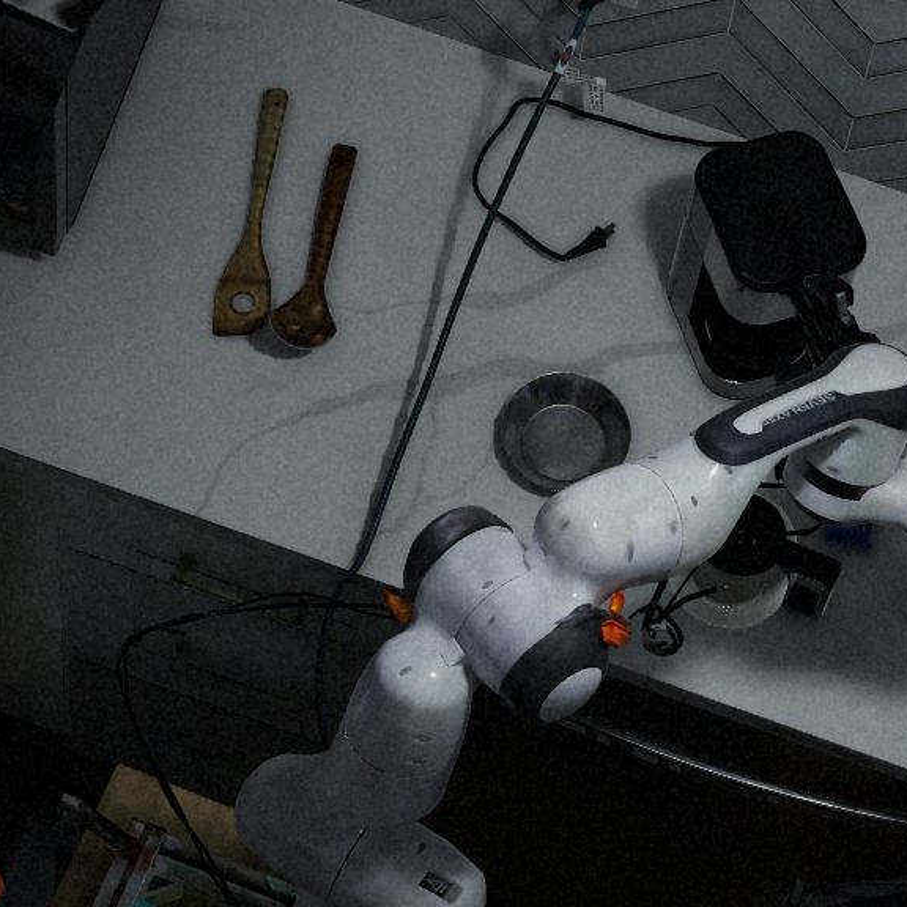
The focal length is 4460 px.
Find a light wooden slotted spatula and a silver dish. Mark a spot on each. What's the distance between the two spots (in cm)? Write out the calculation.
Light wooden slotted spatula: at (257, 279), depth ≈ 466.0 cm
Silver dish: at (548, 452), depth ≈ 460.2 cm
Gap across the image ≈ 35.3 cm
Depth gap = 466.0 - 460.2 = 5.8 cm
Distance = √(gap across the image² + depth gap²) = √(35.3² + 5.8²) = 35.8 cm
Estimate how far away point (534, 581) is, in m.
3.96
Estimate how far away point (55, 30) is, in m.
4.40
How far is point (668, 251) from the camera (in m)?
4.72
